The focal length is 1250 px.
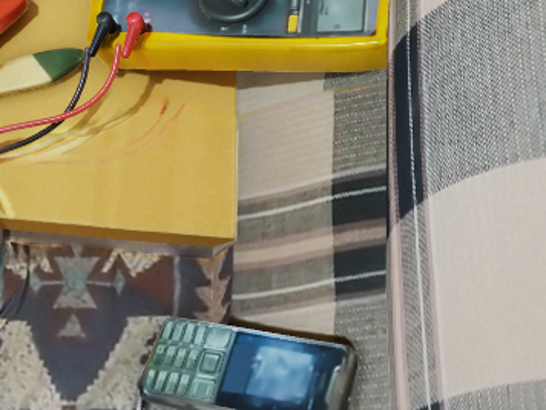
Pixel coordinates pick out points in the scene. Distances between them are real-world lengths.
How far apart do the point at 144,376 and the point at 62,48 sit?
204 millimetres

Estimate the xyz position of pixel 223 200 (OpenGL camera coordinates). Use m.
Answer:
(-0.029, 0.003, -0.760)

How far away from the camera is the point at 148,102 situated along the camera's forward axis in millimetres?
776

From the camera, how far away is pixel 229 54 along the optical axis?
738 millimetres

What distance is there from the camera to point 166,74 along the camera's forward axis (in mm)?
786

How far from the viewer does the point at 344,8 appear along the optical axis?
72.5cm

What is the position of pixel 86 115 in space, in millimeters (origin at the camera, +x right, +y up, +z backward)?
(-109, 53, -763)

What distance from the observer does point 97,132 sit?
76.0 centimetres

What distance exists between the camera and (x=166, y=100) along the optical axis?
77.9 centimetres

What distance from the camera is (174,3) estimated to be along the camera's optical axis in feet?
2.470

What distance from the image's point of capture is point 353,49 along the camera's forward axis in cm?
71.3

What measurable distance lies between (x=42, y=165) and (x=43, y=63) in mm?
63

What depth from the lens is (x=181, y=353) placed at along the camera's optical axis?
0.708 meters

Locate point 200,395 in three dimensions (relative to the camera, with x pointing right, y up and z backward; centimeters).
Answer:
(-3.8, -10.2, -69.1)

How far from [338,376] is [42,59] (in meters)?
0.264

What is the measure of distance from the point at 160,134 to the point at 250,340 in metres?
0.148
